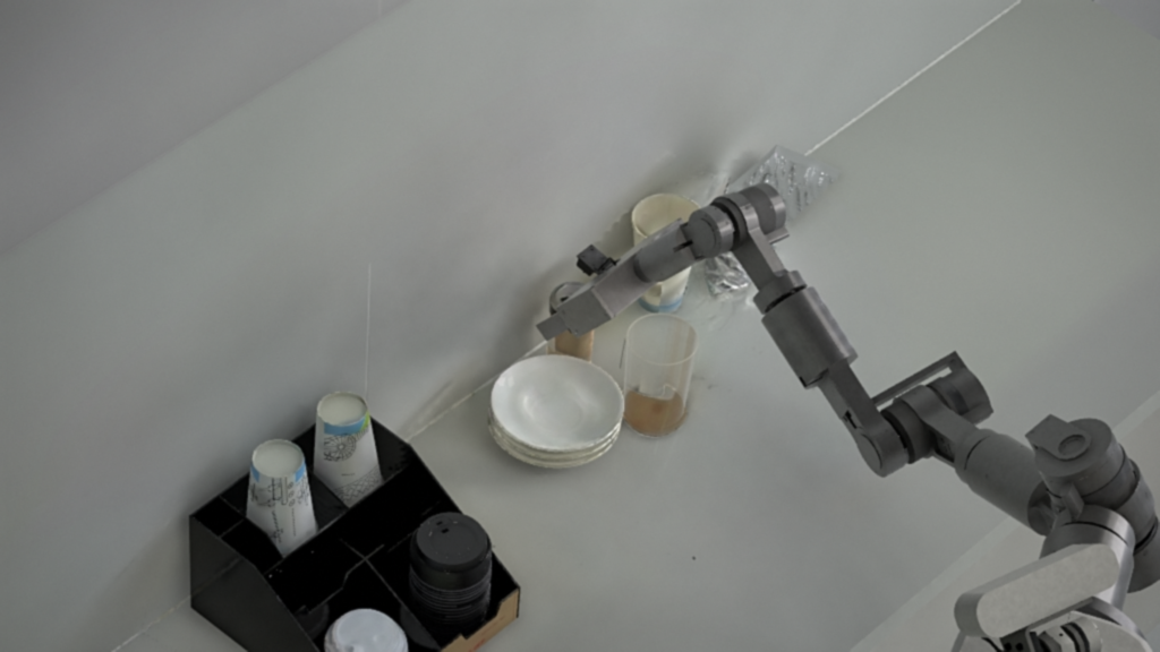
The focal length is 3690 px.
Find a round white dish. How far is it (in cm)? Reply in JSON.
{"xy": [529, 394], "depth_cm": 441.0}
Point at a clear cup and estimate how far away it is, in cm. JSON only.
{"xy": [658, 380], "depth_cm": 436.9}
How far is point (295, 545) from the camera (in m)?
4.123
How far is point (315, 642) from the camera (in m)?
4.134
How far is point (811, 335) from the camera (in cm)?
411.3
